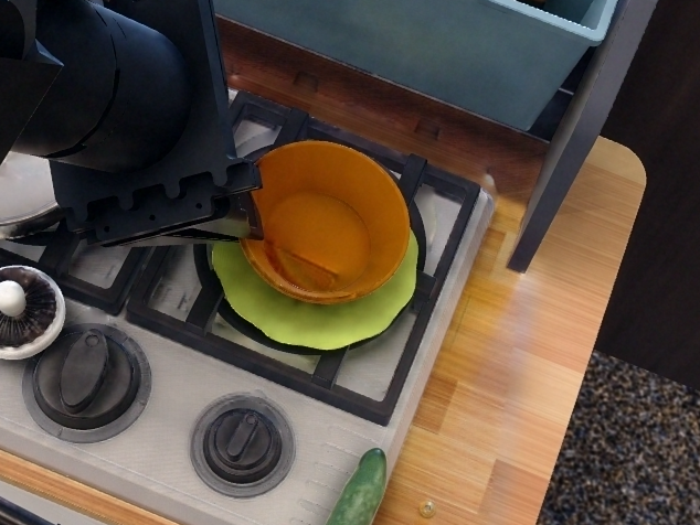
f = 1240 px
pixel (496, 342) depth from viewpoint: 62 centimeters
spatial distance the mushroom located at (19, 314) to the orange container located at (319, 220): 14 centimeters
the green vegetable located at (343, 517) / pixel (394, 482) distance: 5 centimeters
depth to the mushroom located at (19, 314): 57 centimeters
